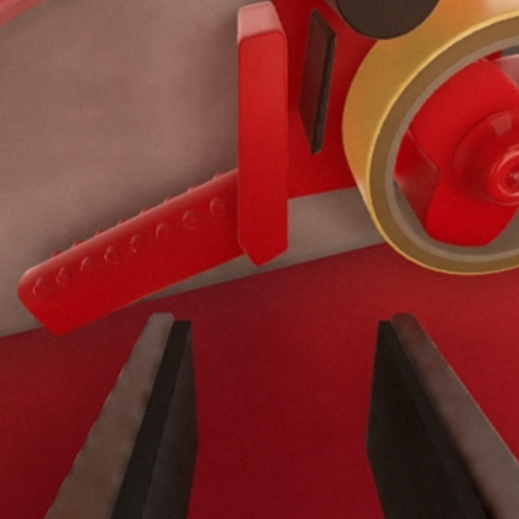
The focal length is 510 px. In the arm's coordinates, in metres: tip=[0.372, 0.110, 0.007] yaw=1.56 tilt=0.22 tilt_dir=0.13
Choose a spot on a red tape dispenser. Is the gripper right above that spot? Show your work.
Red tape dispenser: at (374, 66)
Spot straight below the gripper: (263, 190)
Offset right in the picture ≈ 0.038 m
Offset up in the picture ≈ 0.029 m
Picture right, in the arm's axes = (cos(yaw), sin(yaw)) = (cos(1.56), sin(1.56)) = (0.011, 1.000)
Picture up, in the arm's axes = (-sin(yaw), cos(yaw)) = (-1.000, 0.011)
Move = offset right × picture right + offset up × picture up = 0.038 × (0.011, 1.000) + 0.029 × (-1.000, 0.011) = (-0.029, 0.038) m
Target = tip + move = (0.372, 0.110) + (-0.029, 0.038) = (0.343, 0.148) m
Distance to move = √((-0.029)² + 0.038²) = 0.048 m
Lined up (within 0.02 m)? 0.048 ≥ 0.02, so no
